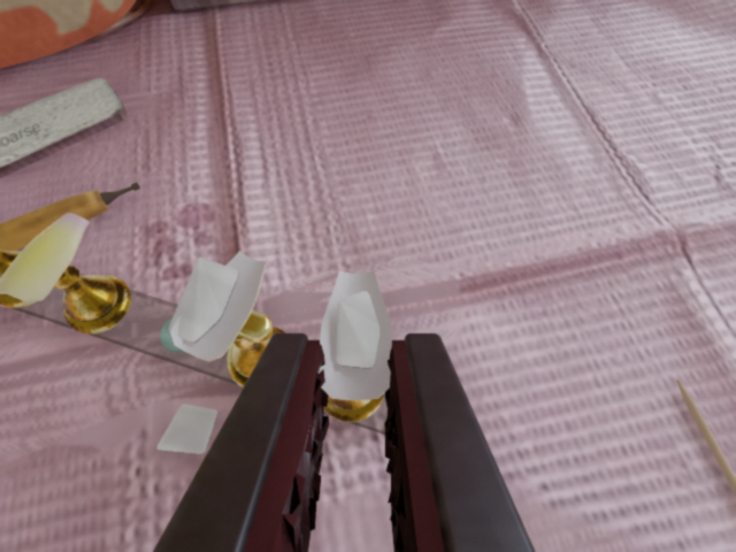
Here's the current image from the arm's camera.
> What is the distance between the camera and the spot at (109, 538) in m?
0.092 m
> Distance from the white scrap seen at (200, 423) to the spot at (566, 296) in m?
0.094 m
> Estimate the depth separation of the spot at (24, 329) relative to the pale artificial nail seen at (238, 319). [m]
0.034 m
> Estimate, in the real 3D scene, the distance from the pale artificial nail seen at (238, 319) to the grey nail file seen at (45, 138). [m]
0.109 m
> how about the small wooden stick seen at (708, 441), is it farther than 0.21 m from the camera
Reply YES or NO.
NO
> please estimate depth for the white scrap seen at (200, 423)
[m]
0.100 m
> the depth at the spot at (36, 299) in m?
0.086 m
